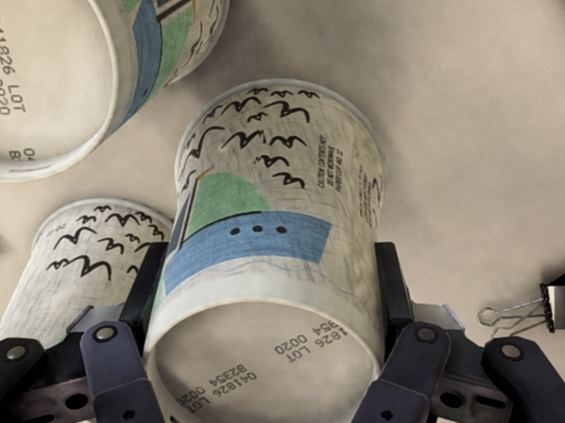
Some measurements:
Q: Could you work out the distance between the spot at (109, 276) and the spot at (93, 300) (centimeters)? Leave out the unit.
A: 1.6
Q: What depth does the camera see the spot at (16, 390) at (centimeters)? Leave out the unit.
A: 12.3
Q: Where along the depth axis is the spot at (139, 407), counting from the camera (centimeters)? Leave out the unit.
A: 11.1
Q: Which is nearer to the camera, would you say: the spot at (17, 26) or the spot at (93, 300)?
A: spot at (17, 26)
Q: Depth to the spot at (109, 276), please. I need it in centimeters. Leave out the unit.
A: 24.3
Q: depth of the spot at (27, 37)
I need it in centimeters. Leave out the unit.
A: 12.7
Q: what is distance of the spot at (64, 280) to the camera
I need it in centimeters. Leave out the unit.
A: 23.6
